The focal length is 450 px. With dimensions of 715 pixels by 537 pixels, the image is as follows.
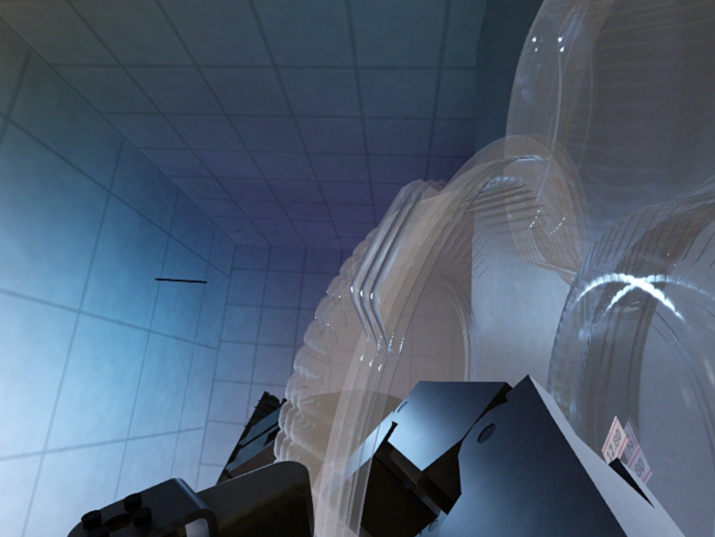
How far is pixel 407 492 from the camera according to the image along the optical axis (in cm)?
11.4

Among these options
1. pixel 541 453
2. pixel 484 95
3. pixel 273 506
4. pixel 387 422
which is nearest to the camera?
pixel 541 453

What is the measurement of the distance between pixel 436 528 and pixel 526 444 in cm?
7.9

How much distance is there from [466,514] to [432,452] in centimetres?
2.5

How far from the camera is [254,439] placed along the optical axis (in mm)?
378

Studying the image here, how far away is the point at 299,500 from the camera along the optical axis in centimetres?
11.0

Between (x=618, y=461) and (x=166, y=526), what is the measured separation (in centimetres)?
8.8

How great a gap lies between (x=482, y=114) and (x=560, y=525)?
1.077 metres

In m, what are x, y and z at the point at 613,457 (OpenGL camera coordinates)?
(0.101, -0.075, -0.178)

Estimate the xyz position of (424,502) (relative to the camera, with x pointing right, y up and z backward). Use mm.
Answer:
(17, -60, -115)

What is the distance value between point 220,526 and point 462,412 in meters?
0.062

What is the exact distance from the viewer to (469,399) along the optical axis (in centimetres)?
8.7

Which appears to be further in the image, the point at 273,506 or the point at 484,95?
the point at 484,95

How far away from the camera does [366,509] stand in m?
0.115

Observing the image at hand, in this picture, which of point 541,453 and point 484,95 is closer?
point 541,453

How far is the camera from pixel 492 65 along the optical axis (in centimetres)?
91.3

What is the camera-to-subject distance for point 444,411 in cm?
9.4

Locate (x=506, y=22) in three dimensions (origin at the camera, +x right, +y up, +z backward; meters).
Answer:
(0.265, 0.437, -0.797)

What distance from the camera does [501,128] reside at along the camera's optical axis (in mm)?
789

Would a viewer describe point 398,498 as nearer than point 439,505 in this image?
No

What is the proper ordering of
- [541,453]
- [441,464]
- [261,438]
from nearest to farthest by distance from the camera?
[541,453] < [441,464] < [261,438]

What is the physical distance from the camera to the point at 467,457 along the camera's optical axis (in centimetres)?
6.9
